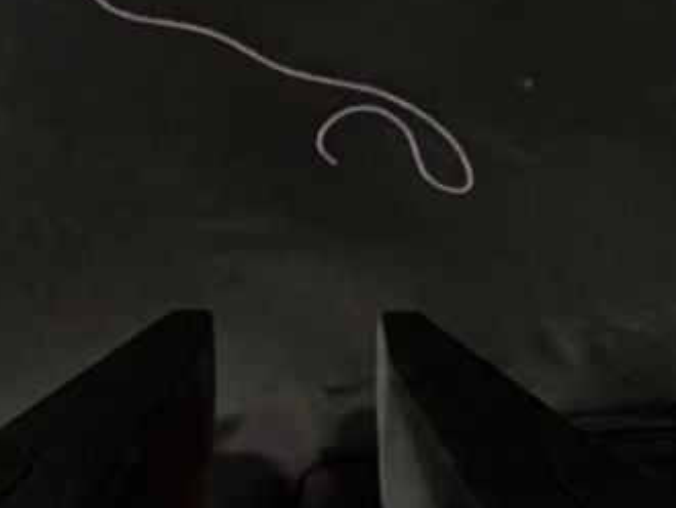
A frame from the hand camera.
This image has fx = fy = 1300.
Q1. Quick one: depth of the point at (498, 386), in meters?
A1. Depth: 0.106 m.

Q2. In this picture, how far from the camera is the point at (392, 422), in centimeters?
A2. That's 11.5 cm.

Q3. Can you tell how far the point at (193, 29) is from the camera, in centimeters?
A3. Around 28.6 cm.

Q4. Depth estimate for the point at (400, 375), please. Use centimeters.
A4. I'd say 11.0 cm.

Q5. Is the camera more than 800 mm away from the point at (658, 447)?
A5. nope

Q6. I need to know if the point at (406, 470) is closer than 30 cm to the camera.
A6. yep

